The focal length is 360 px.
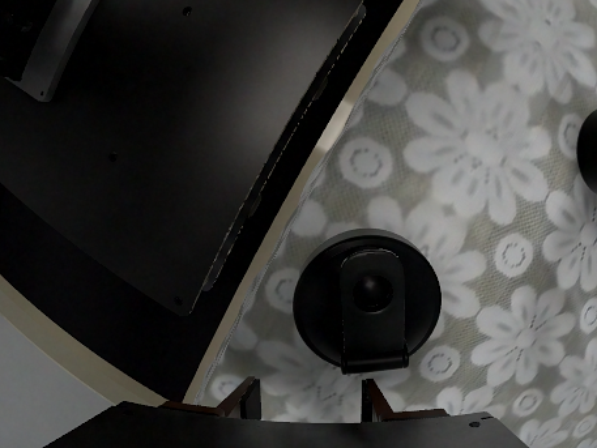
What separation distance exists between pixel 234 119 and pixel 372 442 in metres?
0.345

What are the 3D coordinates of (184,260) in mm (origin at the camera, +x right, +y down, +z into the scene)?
(-136, 43, 410)

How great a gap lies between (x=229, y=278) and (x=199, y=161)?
471 millimetres

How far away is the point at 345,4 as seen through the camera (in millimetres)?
339

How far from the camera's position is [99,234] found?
0.415 meters

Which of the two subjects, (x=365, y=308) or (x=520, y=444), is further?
(x=365, y=308)

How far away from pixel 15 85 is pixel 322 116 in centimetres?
58.4

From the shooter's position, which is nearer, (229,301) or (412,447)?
(412,447)

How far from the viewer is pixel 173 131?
1.254 feet

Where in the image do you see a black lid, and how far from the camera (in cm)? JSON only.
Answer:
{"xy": [363, 272], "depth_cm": 16.2}

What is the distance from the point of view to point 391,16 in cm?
66.5

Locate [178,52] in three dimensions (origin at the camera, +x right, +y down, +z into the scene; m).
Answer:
(-0.143, -0.196, 0.364)

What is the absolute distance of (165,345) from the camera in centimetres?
86.6

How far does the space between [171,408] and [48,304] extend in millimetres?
1057

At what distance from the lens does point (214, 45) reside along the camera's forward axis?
1.180ft

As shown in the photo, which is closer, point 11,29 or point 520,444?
point 520,444

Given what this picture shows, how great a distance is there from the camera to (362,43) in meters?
0.684

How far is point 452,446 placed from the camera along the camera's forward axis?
0.283 feet
